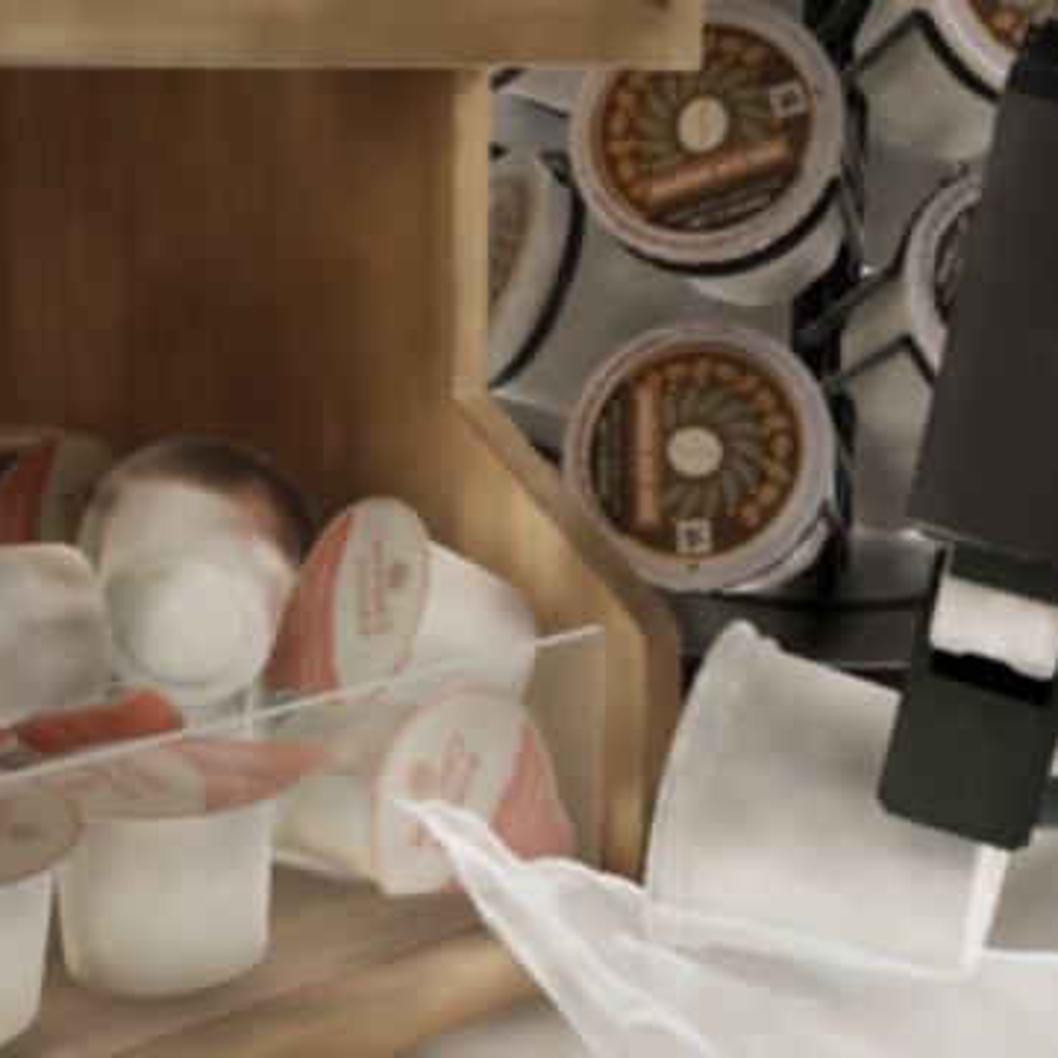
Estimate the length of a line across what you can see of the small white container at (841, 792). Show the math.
Real size ≈ 3.7 cm
Endpoints: (806, 934), (869, 681)
Size in pixels = √((869 - 806)² + (934 - 681)²) = 261 px
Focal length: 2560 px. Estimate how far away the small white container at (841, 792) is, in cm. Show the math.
Depth = focal length · real size / size in pixels = 2560 · 3.7 / 261 = 36.3 cm
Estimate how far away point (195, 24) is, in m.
0.29
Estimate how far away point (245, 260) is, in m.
0.41
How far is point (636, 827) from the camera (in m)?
0.38
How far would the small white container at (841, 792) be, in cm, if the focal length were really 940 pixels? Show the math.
Depth = focal length · real size / size in pixels = 940 · 3.7 / 261 = 13.3 cm
